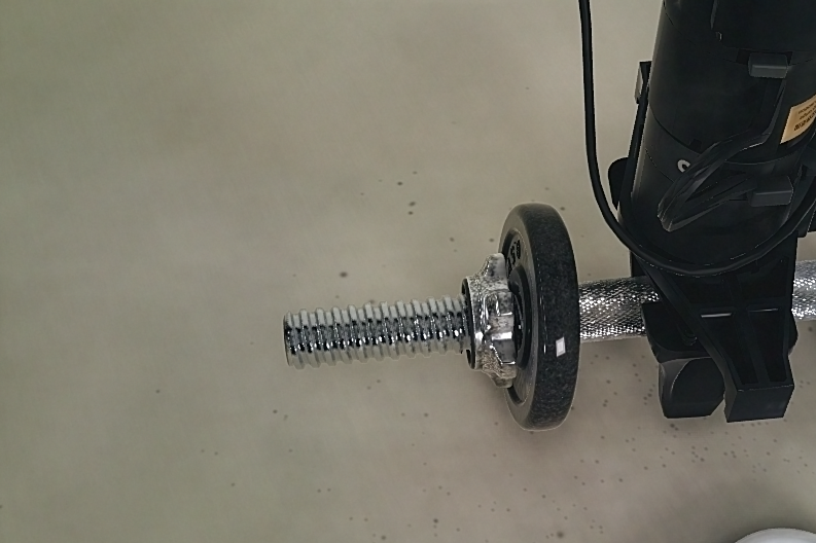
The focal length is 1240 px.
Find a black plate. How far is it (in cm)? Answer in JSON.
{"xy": [536, 248], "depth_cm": 47.1}
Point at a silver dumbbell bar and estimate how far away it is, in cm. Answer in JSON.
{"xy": [321, 338], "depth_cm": 48.7}
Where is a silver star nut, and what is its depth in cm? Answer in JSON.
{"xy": [494, 283], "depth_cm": 49.3}
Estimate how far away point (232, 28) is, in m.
0.697
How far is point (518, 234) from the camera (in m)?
0.506
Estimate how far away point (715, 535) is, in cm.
49.9
